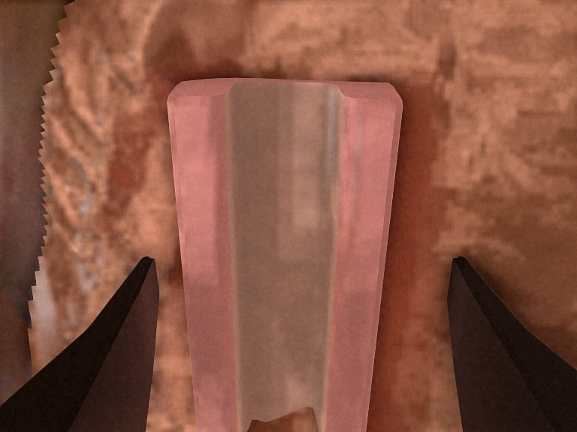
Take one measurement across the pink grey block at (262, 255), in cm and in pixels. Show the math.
Actual span ~ 4.5 cm
Opposite edges: (181, 255), (385, 255)
Apparent span = 385 - 181 = 204 px
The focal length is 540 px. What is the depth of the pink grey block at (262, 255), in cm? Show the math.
Distance = focal length * actual span / apparent span = 540 * 4.5 / 204 = 11.9 cm
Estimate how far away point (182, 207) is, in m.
0.11
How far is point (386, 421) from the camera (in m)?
0.16
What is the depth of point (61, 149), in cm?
12.7
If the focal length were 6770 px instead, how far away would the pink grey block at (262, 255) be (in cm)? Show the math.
Distance = focal length * actual span / apparent span = 6770 * 4.5 / 204 = 149.3 cm
